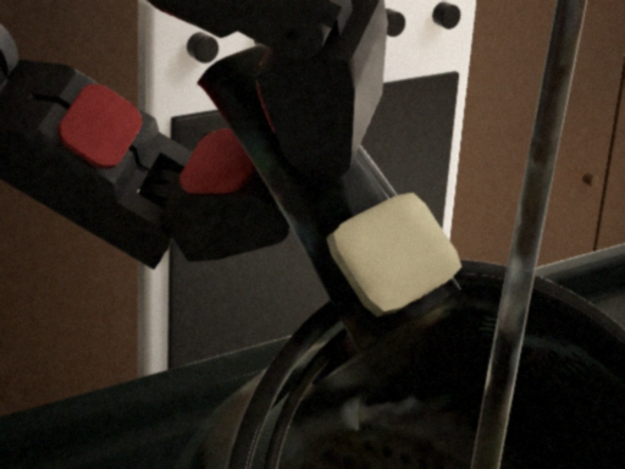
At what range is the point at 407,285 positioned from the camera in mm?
451

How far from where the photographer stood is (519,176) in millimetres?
2276

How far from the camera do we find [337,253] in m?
0.446

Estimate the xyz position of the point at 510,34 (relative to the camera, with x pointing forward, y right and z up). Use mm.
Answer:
(2134, 324, 326)

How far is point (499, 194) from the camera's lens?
2.266 meters

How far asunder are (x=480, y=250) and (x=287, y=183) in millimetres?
1860

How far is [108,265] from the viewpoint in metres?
1.725

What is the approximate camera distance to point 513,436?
1.913 ft

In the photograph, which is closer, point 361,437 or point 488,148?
point 361,437

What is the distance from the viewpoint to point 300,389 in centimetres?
45.8

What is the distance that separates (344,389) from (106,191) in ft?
0.463

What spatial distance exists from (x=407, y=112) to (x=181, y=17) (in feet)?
4.912

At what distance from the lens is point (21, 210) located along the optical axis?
5.317 feet

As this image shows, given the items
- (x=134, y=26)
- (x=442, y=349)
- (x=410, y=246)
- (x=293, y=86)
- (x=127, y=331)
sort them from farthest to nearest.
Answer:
1. (x=127, y=331)
2. (x=134, y=26)
3. (x=442, y=349)
4. (x=410, y=246)
5. (x=293, y=86)

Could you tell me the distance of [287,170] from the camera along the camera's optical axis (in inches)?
18.02

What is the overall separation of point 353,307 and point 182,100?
1269mm

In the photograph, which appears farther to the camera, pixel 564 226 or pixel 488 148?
pixel 564 226

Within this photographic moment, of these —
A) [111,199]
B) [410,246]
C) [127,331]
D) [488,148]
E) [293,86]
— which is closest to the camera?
[293,86]

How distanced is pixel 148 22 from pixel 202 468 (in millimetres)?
1206

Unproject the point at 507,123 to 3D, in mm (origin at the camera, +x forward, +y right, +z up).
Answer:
(2209, 329, 186)

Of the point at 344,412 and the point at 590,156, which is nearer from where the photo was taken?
the point at 344,412

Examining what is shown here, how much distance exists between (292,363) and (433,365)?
0.121m

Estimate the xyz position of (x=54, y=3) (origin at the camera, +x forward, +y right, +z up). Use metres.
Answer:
(1.540, -0.304, 0.272)
